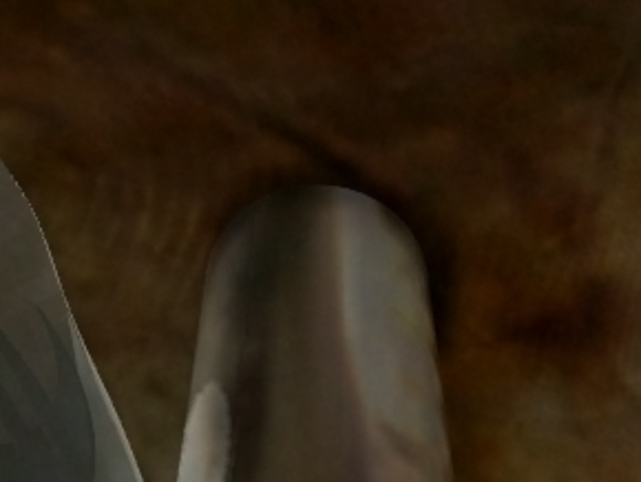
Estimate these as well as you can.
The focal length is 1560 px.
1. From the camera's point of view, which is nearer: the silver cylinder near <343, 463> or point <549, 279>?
silver cylinder near <343, 463>
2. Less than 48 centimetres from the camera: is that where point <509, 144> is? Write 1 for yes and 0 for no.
1
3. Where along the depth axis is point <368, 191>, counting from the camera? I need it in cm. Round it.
22
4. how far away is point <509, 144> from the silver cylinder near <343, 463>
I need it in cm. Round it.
7
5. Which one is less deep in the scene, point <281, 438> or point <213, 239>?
point <281, 438>
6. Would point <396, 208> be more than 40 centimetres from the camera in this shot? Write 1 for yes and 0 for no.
0
